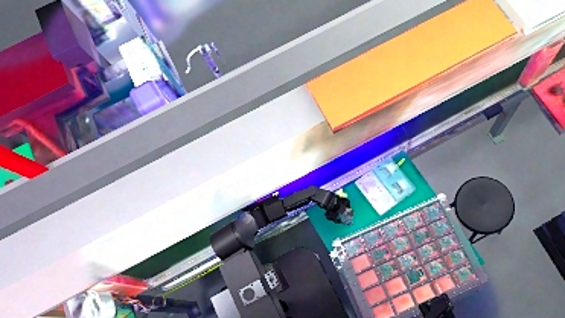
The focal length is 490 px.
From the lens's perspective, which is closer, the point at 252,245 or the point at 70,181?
the point at 70,181

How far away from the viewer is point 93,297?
6.442 feet

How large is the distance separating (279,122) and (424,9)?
98.5 centimetres

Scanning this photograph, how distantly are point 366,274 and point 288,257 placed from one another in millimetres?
802

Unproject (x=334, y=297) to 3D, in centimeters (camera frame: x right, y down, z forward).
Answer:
(28.4, 75.0, 265.9)

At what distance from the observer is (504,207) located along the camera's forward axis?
7.832 ft

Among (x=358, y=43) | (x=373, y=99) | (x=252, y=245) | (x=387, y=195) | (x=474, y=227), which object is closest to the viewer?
(x=358, y=43)

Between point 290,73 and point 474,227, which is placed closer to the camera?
point 290,73

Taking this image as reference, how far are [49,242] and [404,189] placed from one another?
143.0 cm

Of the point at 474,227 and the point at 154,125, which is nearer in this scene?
the point at 154,125

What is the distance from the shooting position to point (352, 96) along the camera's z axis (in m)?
1.867

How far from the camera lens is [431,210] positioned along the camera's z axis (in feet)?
6.773

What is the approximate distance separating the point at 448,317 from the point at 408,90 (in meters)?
0.835

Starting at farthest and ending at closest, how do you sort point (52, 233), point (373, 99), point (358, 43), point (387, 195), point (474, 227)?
point (474, 227) → point (387, 195) → point (52, 233) → point (373, 99) → point (358, 43)

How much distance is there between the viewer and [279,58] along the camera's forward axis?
1.052 metres

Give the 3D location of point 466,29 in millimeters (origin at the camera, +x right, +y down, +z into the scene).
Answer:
(724, -509, 1870)

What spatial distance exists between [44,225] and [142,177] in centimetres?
40.4

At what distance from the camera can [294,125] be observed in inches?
75.98

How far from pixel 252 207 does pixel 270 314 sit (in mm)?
564

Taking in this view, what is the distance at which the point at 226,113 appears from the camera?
1.033m

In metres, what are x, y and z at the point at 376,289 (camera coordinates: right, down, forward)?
(0.392, 0.541, 2.012)

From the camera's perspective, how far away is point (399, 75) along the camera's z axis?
73.21 inches

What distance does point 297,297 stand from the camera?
269.6 cm
